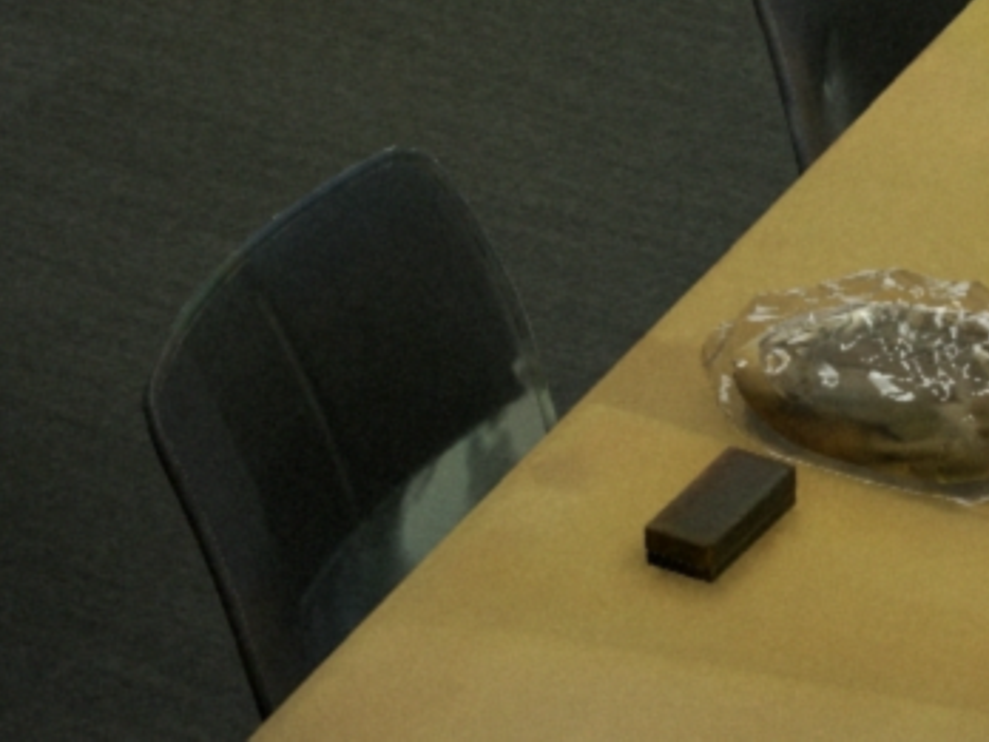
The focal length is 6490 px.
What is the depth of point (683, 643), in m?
4.295
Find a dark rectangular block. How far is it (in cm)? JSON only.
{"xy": [717, 541], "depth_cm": 435.7}
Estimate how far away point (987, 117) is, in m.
4.988
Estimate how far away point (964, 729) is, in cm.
422.8
